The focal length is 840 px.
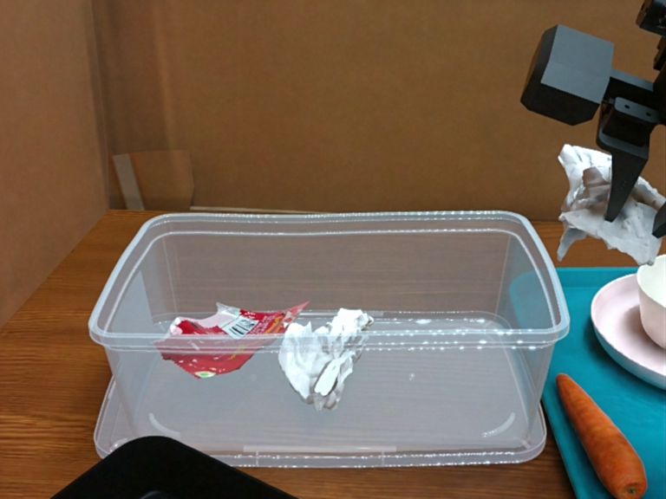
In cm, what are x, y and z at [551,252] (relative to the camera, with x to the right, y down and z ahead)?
(22.5, 0.3, 86.7)

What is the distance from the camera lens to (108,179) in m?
0.97

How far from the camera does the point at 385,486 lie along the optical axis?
566 mm

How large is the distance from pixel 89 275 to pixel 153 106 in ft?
0.69

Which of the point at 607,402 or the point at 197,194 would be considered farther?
the point at 197,194

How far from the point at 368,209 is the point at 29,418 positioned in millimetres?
450

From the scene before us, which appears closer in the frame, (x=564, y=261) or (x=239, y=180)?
(x=564, y=261)

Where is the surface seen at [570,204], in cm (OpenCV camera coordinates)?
(17.1, -3.3, 60.6)

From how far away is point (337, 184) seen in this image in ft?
3.10

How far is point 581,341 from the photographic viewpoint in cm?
71.1

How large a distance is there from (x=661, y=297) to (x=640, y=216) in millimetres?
257

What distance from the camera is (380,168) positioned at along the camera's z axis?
0.93 meters

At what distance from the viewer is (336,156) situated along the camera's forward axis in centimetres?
92.8

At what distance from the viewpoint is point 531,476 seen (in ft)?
1.88

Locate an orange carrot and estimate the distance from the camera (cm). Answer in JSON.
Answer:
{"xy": [629, 482], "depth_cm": 52.9}

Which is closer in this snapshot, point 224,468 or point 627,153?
point 627,153

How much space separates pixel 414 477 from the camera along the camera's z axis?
1.880ft

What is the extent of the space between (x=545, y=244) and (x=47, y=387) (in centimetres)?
51.2
